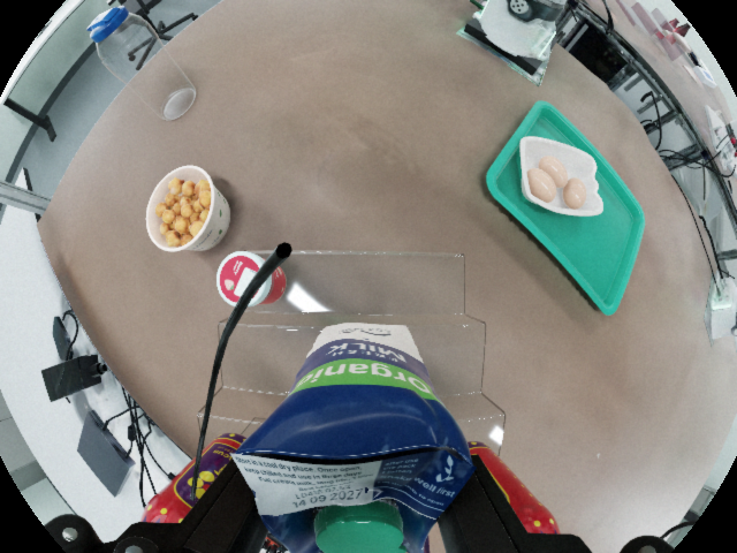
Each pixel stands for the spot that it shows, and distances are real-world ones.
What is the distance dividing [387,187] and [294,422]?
0.356 metres

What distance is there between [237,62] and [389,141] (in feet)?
1.145

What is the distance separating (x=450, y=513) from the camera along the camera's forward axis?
0.181 ft

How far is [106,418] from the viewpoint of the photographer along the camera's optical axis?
1.116 ft

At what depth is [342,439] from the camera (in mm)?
62

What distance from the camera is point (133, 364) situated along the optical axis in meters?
0.344

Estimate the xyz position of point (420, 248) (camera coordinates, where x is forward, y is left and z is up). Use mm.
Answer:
(374, -70, 38)

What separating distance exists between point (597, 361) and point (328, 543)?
1.724 ft

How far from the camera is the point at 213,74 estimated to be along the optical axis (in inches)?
15.22

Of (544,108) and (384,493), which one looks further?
(544,108)

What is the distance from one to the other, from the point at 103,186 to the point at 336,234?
1.651 feet

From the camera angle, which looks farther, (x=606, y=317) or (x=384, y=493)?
(x=606, y=317)

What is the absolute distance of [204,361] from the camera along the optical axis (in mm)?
353

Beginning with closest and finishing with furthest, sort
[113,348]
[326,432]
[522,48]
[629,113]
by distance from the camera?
1. [326,432]
2. [113,348]
3. [522,48]
4. [629,113]

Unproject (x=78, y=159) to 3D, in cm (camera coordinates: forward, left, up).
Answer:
(36.7, 67.8, 27.4)

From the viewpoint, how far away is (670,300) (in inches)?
15.29

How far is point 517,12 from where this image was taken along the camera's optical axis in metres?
0.286
